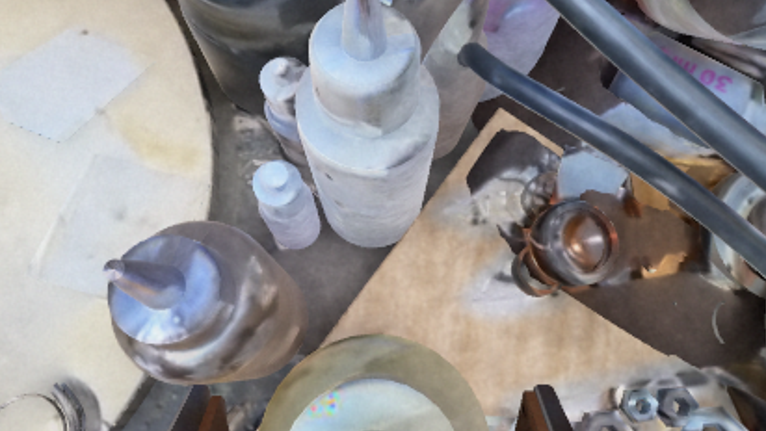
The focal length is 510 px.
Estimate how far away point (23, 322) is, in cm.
21.5
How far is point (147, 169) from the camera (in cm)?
23.2
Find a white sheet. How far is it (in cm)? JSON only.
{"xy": [64, 84], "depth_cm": 24.0}
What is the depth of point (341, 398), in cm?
7.8
